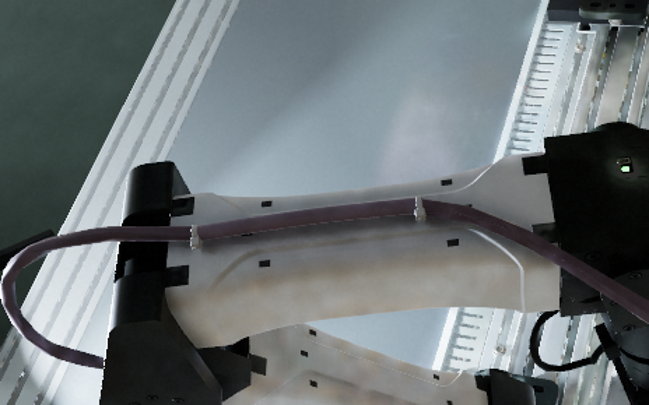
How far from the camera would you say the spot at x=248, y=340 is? About 52.9 cm from the camera.
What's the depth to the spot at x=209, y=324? About 45.2 cm from the camera.
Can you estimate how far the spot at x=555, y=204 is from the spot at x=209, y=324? Best guess: 16.9 cm.
